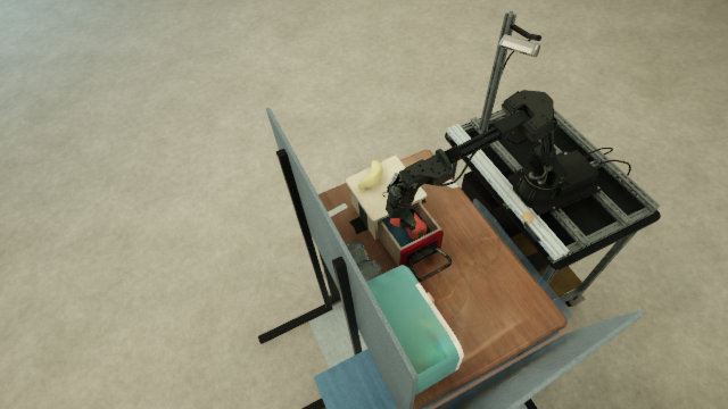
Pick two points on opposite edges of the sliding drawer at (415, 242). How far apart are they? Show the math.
Real size ~ 13.6 cm
Edges: (391, 256), (441, 228)
Size in pixels = sqrt((441 - 391)**2 + (256 - 228)**2) = 57 px
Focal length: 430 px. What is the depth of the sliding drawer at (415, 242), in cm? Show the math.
Distance from the camera = focal length * real size / size in pixels = 430 * 13.6 / 57 = 102.6 cm
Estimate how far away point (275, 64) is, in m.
2.59
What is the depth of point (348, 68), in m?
2.53
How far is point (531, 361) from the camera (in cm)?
93.7
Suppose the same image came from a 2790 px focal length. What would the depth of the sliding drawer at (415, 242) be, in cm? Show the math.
Distance from the camera = focal length * real size / size in pixels = 2790 * 13.6 / 57 = 665.7 cm
